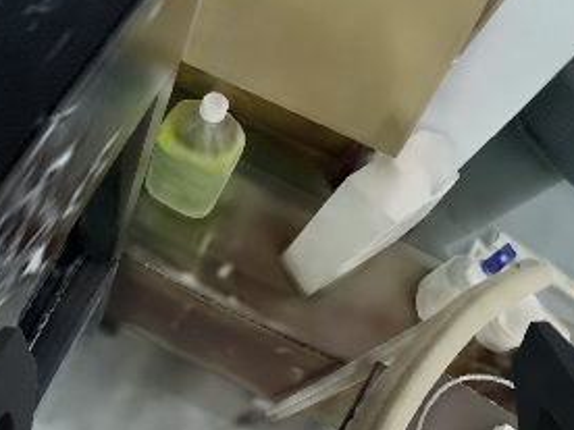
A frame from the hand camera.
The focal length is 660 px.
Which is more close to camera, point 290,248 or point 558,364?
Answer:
point 558,364
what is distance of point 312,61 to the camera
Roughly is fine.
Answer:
62 cm
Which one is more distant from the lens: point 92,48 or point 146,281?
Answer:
point 146,281
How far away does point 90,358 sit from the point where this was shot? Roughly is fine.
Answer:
103 cm
